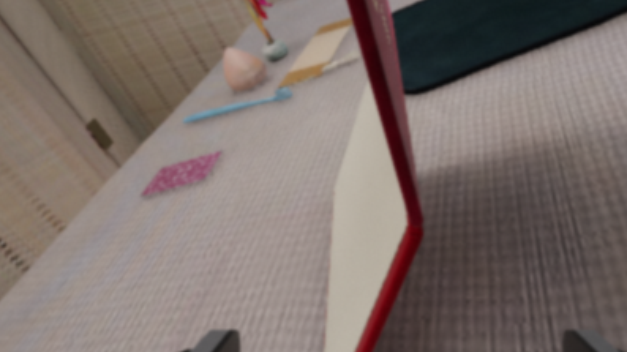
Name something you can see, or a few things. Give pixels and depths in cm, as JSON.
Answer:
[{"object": "red artificial flower", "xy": [261, 27], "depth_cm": 84.4}, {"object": "red certificate booklet", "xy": [376, 169], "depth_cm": 27.9}, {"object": "pink patterned card", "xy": [182, 174], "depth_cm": 65.6}, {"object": "light blue stick", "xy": [286, 90], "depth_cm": 70.5}, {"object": "pink egg-shaped sponge", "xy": [244, 68], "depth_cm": 79.2}]

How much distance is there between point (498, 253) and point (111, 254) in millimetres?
405

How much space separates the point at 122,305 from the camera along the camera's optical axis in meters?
0.494

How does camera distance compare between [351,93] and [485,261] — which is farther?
[351,93]

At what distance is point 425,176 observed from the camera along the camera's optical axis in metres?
0.438

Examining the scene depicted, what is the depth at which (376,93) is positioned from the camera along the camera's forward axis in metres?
0.155

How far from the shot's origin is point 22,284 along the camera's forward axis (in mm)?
615

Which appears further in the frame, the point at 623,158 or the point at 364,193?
the point at 623,158

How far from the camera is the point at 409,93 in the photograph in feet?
1.837

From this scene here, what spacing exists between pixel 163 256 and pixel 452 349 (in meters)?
0.317

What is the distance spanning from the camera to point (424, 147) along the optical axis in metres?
0.472

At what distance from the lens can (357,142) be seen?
14.59 inches

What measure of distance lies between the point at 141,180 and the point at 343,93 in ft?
0.918

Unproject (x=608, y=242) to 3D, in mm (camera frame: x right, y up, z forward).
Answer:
(177, -40, 302)

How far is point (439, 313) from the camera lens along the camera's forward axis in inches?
12.71

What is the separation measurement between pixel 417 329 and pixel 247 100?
0.522 m

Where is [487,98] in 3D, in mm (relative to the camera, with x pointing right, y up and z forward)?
(167, 74, 489)

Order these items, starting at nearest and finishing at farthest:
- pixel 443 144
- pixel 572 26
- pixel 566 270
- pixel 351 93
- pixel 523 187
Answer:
pixel 566 270, pixel 523 187, pixel 443 144, pixel 572 26, pixel 351 93
